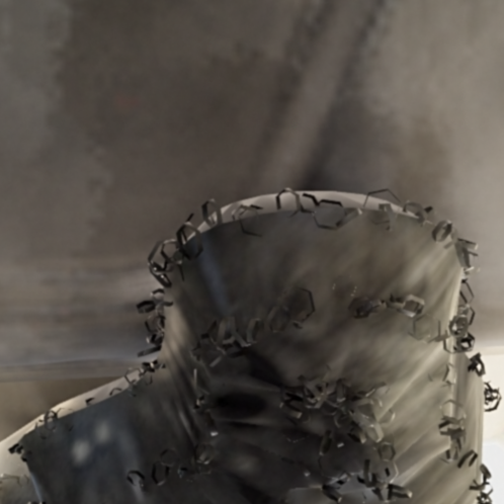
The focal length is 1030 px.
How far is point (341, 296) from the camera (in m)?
0.100
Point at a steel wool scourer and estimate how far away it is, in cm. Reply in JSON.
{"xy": [158, 491], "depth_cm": 13.5}
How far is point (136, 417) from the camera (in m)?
0.136
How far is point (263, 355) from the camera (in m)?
0.101
